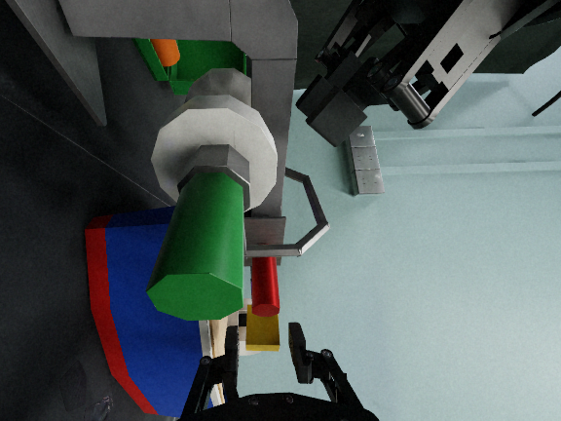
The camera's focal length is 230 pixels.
If you measured from the camera, would the red pin located at x=260, y=283 or point x=375, y=238 be closer?

The red pin located at x=260, y=283.

Is point x=494, y=355 nearer the camera than the white faceted disc located at x=207, y=113, or is it the reverse?

The white faceted disc located at x=207, y=113.

depth from camera for point x=15, y=272
(in cm) A rough figure will do.

9 cm.

camera to point x=340, y=156 distance pls
(in cm) A rough figure will do.

86 cm.

Compared with point x=50, y=295, is point x=450, y=408 closer to the camera?

No.

